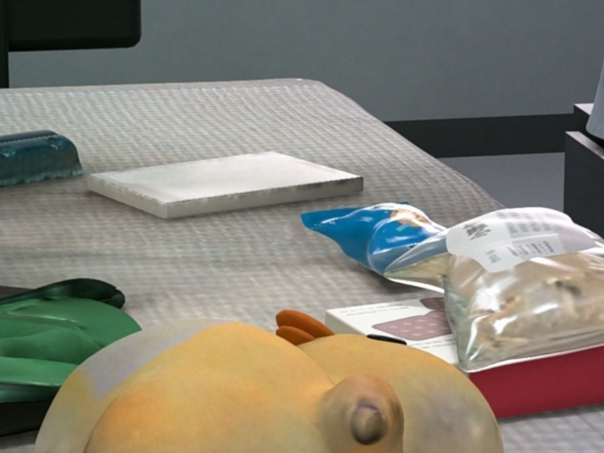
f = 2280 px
measured depth of the white flat box at [151, 197]: 1.37 m
measured depth of the point at [47, 444]: 0.72 m
measured depth of the point at [257, 169]: 1.45 m
measured depth of the point at [8, 44]: 2.98 m
measured depth of the point at [404, 346]: 0.80 m
measured depth of the point at [29, 300]: 1.11 m
the point at [314, 373] depth from viewpoint: 0.74 m
